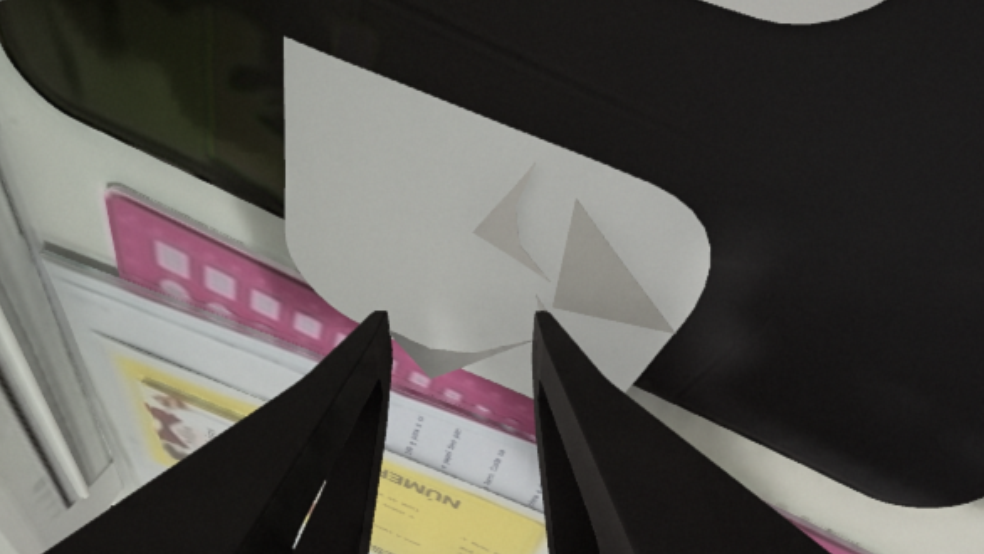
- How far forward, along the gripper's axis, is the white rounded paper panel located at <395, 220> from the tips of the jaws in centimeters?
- 3.4 cm
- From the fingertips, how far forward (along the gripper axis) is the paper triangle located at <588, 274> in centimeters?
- 1.8 cm
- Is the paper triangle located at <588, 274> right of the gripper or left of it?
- Right
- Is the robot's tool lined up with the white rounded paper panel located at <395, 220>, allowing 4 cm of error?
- Yep
